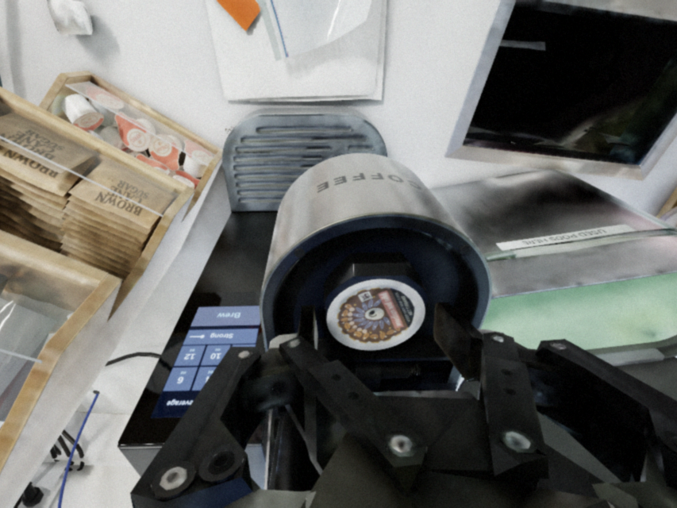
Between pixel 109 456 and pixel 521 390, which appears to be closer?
pixel 521 390

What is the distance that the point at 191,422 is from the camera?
7.8 cm

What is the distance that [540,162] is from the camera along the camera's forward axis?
433 millimetres

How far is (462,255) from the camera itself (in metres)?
0.146

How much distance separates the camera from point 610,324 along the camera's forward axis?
1.152ft

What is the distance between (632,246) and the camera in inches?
11.33

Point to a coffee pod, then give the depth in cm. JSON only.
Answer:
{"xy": [400, 310], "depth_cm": 16.0}

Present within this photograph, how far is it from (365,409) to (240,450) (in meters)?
0.032

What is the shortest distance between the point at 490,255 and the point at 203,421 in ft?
0.944

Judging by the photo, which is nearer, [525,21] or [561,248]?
[561,248]

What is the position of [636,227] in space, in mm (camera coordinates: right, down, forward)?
(277, -25, 309)

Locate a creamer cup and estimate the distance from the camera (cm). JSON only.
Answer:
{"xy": [75, 20], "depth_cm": 28.1}

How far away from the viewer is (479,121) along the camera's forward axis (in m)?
0.685

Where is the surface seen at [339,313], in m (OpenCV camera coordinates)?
(0.000, 0.030, 0.157)

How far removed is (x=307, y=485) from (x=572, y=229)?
32.8 centimetres

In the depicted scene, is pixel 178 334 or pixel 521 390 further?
pixel 178 334

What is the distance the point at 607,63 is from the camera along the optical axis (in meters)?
0.616

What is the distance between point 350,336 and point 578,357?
95mm

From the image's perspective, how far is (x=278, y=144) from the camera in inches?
13.72
